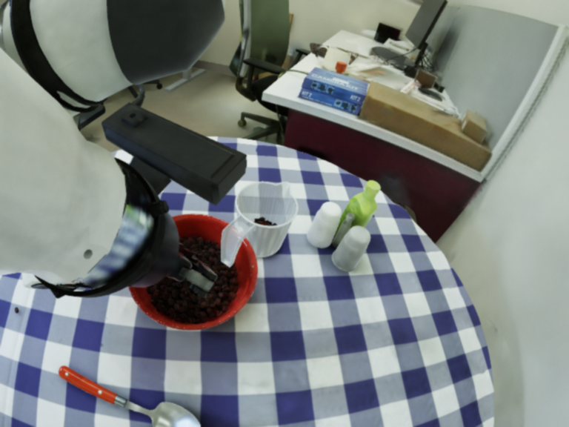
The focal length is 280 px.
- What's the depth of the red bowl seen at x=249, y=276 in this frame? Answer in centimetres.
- approximately 34.1 centimeters
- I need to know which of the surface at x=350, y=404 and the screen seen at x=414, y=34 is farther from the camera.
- the screen seen at x=414, y=34
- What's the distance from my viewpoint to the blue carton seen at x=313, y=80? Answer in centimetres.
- approximately 79.4 centimeters
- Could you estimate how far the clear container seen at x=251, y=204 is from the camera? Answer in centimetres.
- approximately 41.7 centimeters
